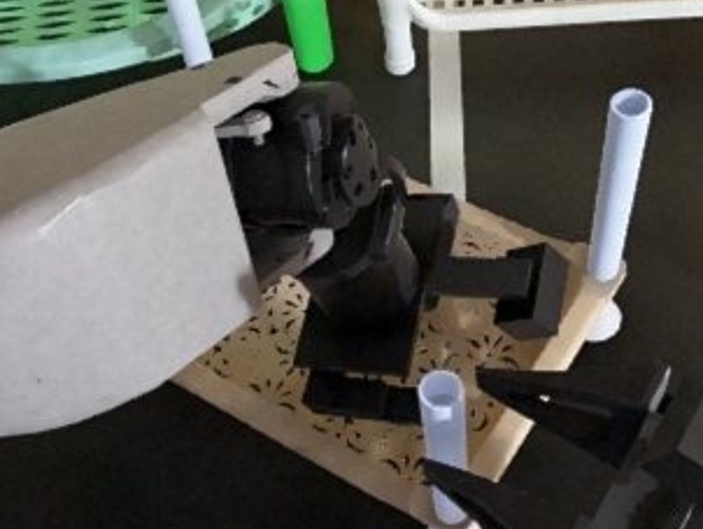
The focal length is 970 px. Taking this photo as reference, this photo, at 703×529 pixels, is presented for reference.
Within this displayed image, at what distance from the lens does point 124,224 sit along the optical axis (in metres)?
0.346

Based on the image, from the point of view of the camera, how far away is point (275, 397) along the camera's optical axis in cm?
61.4

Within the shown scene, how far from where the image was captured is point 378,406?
1.692ft

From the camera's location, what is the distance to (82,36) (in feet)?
2.527

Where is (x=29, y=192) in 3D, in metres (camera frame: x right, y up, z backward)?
(-0.111, 0.024, -0.334)

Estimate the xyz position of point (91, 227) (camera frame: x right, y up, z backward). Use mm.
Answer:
(-90, 13, -338)

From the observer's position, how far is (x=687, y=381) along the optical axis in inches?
12.10

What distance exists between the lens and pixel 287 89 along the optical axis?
405mm

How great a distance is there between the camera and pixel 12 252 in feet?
1.063

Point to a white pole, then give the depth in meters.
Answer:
(445,432), 0.408 meters

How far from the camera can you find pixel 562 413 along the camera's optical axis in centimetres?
41.3

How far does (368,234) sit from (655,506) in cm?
18.5

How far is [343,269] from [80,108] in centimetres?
13.9

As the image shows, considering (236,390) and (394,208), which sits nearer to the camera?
(394,208)

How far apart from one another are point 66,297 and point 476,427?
1.039 feet

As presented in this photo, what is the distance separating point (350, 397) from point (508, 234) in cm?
15.7

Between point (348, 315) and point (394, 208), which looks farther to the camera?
point (348, 315)

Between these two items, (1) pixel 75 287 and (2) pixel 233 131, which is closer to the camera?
(1) pixel 75 287
